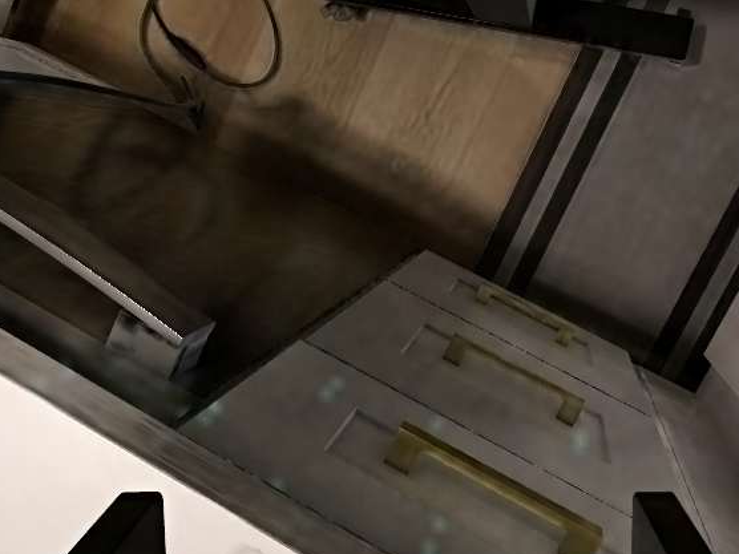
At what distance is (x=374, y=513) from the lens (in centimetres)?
39.3

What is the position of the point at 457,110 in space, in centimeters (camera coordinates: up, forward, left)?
(30.8, 114.5, -16.5)

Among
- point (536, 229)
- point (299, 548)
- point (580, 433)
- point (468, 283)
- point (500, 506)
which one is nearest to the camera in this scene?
point (299, 548)

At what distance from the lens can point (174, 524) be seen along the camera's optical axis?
333 millimetres

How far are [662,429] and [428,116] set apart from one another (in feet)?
2.17

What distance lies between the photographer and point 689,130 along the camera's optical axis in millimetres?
1034

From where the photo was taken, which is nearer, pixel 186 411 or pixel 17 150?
pixel 186 411

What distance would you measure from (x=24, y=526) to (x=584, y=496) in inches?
14.66

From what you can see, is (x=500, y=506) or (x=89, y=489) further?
(x=500, y=506)

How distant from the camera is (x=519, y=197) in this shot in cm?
113.7

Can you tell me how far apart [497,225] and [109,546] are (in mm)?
1090

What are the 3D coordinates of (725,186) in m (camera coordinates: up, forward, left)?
(0.155, 1.035, -0.613)

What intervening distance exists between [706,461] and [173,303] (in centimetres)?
63.7

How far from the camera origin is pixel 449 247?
3.929ft

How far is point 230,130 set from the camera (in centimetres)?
127.8

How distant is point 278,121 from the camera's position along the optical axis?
4.089ft

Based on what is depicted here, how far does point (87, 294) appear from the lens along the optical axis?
50.0cm
